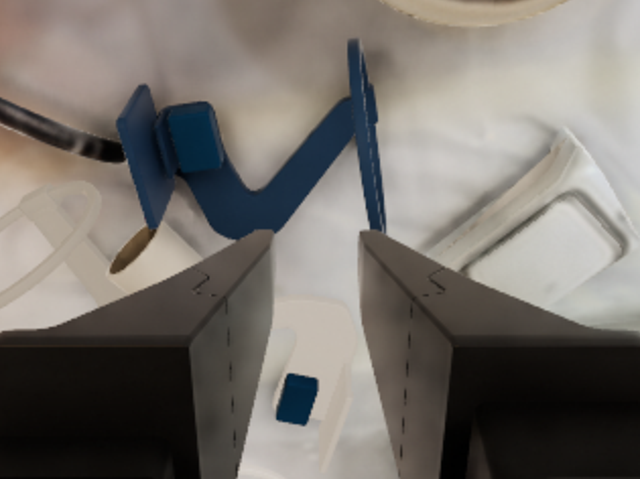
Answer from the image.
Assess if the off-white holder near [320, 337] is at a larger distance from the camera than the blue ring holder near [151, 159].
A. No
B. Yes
B.
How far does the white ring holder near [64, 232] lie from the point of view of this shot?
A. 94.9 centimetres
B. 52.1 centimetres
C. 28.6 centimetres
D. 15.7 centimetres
C.
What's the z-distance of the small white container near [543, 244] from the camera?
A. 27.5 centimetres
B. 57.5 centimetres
A.
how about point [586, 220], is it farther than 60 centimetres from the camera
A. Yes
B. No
B.
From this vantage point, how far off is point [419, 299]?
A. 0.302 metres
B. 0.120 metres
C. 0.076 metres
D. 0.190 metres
B.
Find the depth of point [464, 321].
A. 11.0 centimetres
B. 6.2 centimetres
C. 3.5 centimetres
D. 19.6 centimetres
A.
